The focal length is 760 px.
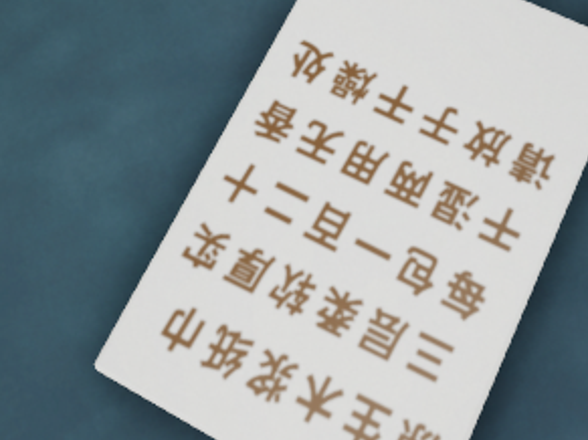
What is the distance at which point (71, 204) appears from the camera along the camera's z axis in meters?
0.231

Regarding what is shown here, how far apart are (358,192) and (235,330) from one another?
48mm

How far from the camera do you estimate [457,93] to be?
20.7 cm

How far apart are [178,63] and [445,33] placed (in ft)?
0.273

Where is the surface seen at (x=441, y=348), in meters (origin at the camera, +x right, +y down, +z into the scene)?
(0.038, 0.032, 0.196)

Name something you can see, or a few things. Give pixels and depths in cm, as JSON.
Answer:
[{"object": "white printed packet", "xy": [366, 332], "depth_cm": 19.9}]

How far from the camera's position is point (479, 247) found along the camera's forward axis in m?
0.199

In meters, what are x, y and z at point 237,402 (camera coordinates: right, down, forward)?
(-0.014, 0.045, 0.200)

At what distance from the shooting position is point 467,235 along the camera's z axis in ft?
0.656

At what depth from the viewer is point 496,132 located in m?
0.204

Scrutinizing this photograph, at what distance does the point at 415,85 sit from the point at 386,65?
0.010 meters

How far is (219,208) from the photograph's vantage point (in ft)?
0.685

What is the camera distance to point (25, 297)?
0.227 m

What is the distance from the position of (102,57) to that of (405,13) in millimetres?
96

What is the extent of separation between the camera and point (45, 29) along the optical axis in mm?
242
